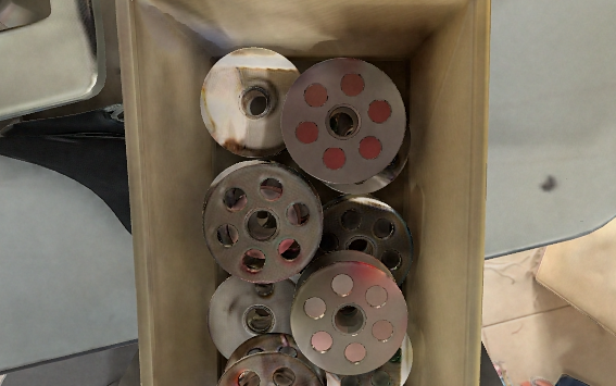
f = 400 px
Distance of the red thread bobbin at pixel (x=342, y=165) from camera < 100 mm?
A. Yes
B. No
A
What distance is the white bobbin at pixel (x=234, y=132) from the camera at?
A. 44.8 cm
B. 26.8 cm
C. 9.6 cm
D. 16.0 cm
C
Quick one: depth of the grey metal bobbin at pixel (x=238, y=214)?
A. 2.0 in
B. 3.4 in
B
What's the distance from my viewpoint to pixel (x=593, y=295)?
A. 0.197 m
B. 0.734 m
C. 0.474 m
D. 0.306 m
B
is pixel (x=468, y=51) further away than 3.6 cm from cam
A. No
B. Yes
B
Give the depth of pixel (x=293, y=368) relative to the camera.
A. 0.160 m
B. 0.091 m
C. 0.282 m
B
